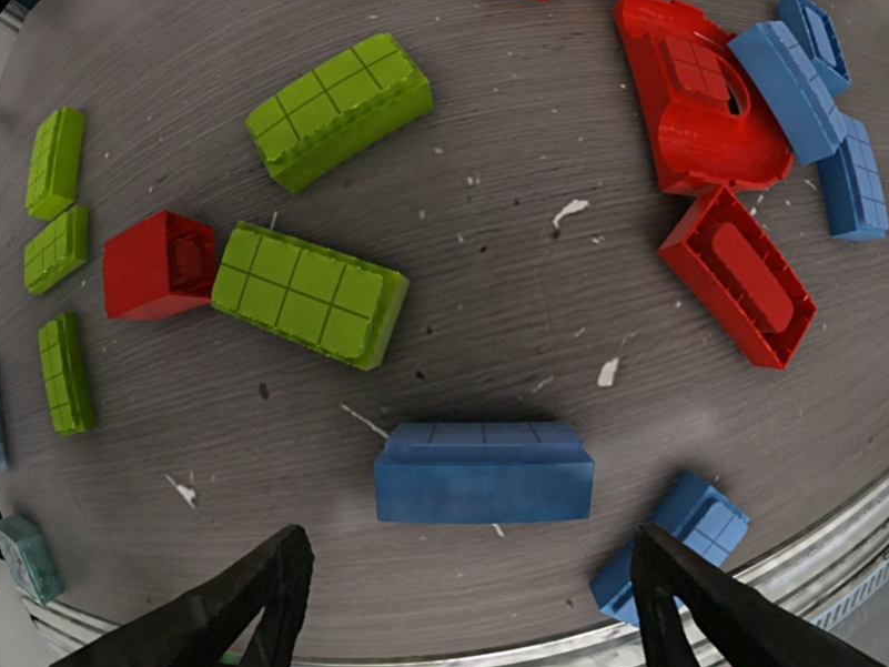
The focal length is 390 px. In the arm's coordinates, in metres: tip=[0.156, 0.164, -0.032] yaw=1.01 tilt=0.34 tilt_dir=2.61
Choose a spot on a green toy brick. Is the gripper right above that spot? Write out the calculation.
Green toy brick: pixel (355, 297)
Spot straight below the gripper: (471, 485)
Offset right in the picture ≈ -0.034 m
Offset up in the picture ≈ 0.067 m
Picture right, in the arm's axes = (cos(yaw), sin(yaw)) = (cos(1.01), sin(1.01)) = (0.532, 0.847)
Picture up, in the arm's axes = (-sin(yaw), cos(yaw)) = (-0.847, 0.532)
Move = offset right * picture right + offset up * picture up = -0.034 * (0.532, 0.847) + 0.067 * (-0.847, 0.532) = (-0.075, 0.007) m
Goal = tip + move = (0.156, 0.164) + (-0.075, 0.007) = (0.081, 0.171) m
Length of the move = sqrt((-0.075)^2 + 0.007^2) = 0.075 m
Lined up (within 0.02 m)? 0.075 >= 0.02, so no
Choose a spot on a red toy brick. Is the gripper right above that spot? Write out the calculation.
Red toy brick: pixel (141, 281)
Spot straight below the gripper: (471, 485)
Offset right in the picture ≈ -0.117 m
Offset up in the picture ≈ 0.078 m
Picture right, in the arm's axes = (cos(yaw), sin(yaw)) = (cos(1.01), sin(1.01)) = (0.532, 0.847)
Picture up, in the arm's axes = (-sin(yaw), cos(yaw)) = (-0.847, 0.532)
Move = offset right * picture right + offset up * picture up = -0.117 * (0.532, 0.847) + 0.078 * (-0.847, 0.532) = (-0.128, -0.058) m
Goal = tip + move = (0.156, 0.164) + (-0.128, -0.058) = (0.028, 0.106) m
Length of the move = sqrt((-0.128)^2 + (-0.058)^2) = 0.141 m
Lined up (within 0.02 m)? 0.141 >= 0.02, so no
